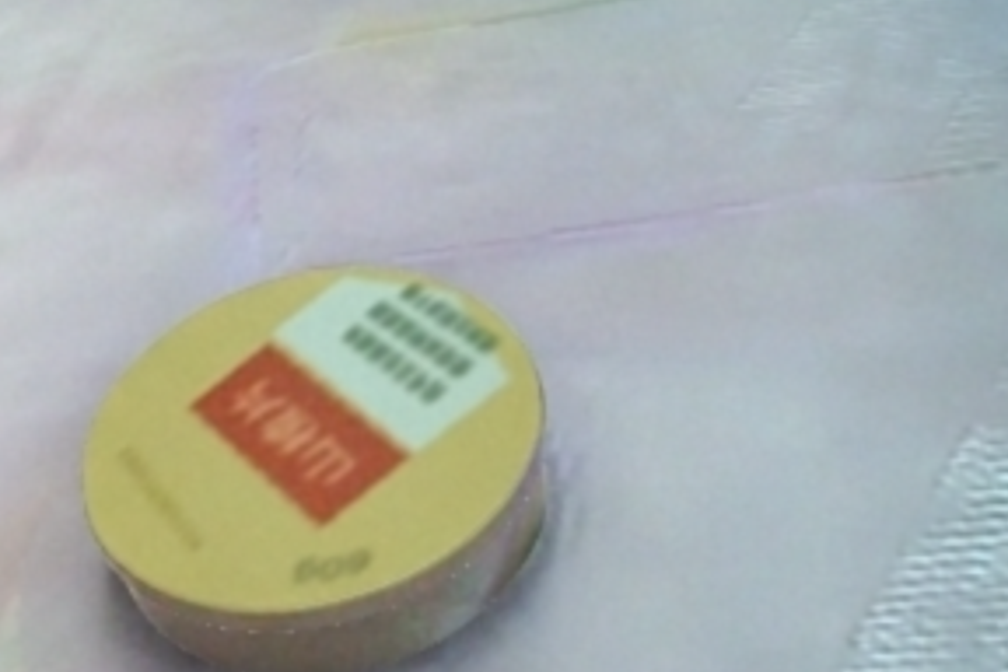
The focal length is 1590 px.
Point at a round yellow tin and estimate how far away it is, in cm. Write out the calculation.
Location: (334, 477)
Opposite edges: (80, 472), (546, 472)
Size in pixels = 546 − 80 = 466 px
Physical size ≈ 7.9 cm
Depth = focal length × physical size ÷ size in pixels = 1590 × 7.9 ÷ 466 = 27.0 cm
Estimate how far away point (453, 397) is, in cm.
26.8
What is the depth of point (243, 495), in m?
0.261
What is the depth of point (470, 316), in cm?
28.1
